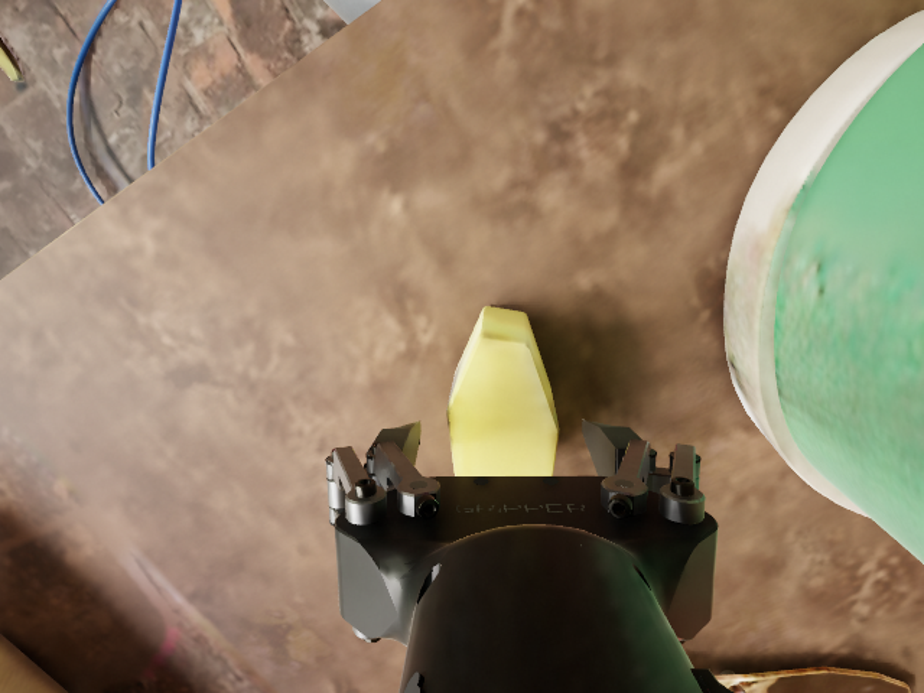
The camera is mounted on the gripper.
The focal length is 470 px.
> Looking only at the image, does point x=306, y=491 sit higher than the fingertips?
no
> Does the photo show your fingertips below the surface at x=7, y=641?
no
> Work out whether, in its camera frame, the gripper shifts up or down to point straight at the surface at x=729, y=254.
up
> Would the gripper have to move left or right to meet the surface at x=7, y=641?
left
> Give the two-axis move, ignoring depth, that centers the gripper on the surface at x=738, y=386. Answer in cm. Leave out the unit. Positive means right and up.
[+12.4, +1.4]
